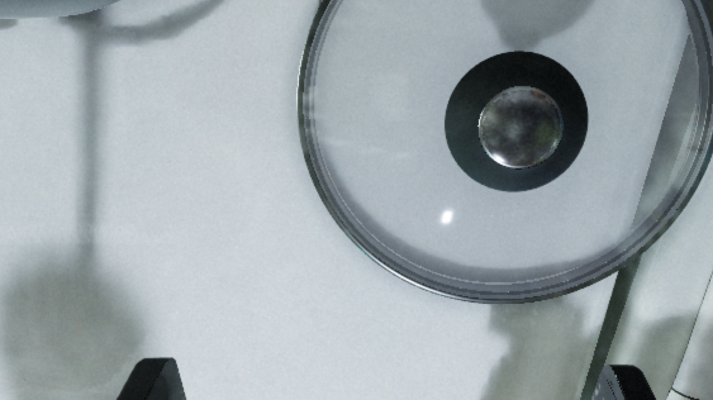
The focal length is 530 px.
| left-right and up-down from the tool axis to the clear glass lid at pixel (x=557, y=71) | Right 0.06m, up 0.04m |
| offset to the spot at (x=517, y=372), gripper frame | Right 0.07m, down 0.13m, forward 0.11m |
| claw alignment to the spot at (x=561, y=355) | Right 0.09m, down 0.12m |
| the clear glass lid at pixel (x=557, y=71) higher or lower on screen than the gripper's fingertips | Higher |
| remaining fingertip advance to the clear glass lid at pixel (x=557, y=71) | 0.09m |
